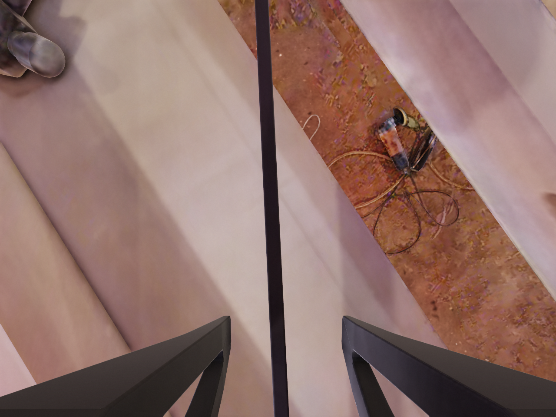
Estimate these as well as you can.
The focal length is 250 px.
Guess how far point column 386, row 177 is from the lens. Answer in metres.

Roughly 1.099m

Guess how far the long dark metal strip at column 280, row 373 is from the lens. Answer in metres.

Roughly 0.094m

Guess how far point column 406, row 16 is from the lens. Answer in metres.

Roughly 0.184m

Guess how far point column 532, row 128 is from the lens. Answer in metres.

Roughly 0.155m

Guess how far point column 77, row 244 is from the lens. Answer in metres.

Roughly 0.217m

